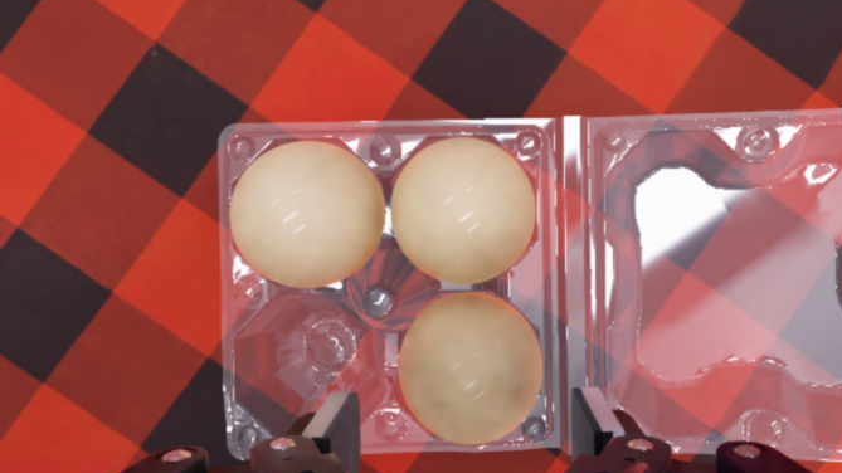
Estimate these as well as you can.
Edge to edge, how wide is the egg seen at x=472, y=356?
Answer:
~4.2 cm
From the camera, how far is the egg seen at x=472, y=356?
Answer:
~20.1 cm
